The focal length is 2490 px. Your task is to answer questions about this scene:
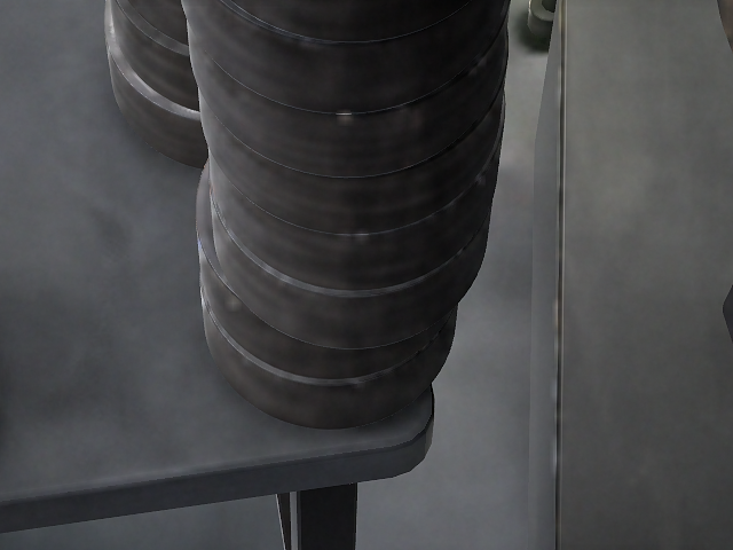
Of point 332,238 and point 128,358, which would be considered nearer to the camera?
point 332,238

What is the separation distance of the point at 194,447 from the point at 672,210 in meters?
0.464

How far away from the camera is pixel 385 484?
5.012ft

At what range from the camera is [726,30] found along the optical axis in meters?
0.885

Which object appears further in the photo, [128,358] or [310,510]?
[310,510]

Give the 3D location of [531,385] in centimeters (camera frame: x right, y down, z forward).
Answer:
(9.9, 6.6, 149.3)

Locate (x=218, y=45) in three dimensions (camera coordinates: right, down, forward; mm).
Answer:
(-42, -65, 709)

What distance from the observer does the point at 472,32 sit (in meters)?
0.705

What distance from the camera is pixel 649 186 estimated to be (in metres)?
1.335

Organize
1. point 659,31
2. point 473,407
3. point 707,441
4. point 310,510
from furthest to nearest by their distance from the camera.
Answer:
point 473,407, point 659,31, point 707,441, point 310,510

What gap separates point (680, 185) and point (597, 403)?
0.138 metres

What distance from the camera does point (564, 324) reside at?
4.258 feet

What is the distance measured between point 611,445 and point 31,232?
401mm

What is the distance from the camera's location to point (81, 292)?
3.167 ft

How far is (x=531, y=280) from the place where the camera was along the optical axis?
5.223ft

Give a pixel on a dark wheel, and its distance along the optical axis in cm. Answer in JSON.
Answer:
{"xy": [313, 88], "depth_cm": 70.2}

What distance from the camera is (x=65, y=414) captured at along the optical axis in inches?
37.10

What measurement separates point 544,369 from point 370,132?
0.676m
